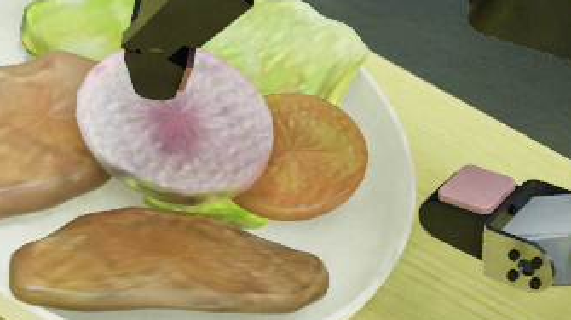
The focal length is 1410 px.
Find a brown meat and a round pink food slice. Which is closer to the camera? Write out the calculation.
Brown meat: at (142, 245), depth ~ 54.2 cm
Round pink food slice: at (205, 131), depth ~ 59.7 cm
Depths: 54.2 < 59.7
Answer: brown meat
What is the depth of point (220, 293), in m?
0.54
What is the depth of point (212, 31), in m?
0.43
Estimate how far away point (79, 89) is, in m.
0.59
